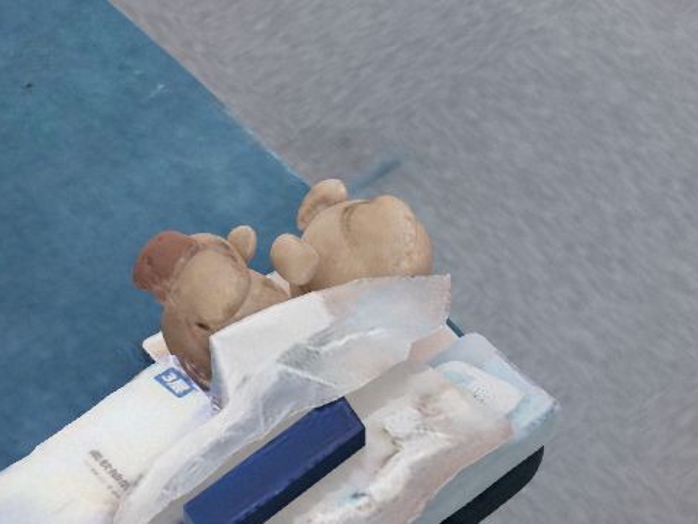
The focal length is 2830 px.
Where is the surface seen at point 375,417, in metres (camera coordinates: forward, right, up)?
(2.262, 0.021, -0.124)

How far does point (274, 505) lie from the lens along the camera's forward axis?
7.200ft

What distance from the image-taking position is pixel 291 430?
7.293 feet

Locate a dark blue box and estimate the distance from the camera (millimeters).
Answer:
(330, 467), 2224 millimeters

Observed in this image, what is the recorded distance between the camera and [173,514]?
2.206 m

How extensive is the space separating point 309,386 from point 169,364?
4.93 inches

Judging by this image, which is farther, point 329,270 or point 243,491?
point 329,270

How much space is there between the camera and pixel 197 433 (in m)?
2.242

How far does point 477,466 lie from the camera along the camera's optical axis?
2266mm

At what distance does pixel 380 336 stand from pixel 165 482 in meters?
0.215

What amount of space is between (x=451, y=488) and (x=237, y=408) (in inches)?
7.15

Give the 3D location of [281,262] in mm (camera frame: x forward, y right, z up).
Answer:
(2313, -55, -1)

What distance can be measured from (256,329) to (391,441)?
0.465 ft

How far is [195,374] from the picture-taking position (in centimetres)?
232.9

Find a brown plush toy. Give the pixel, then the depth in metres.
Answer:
[188, 267], 2.286 metres

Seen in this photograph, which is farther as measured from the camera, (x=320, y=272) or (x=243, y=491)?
(x=320, y=272)

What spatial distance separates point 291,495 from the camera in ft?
7.235

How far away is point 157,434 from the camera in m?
2.253
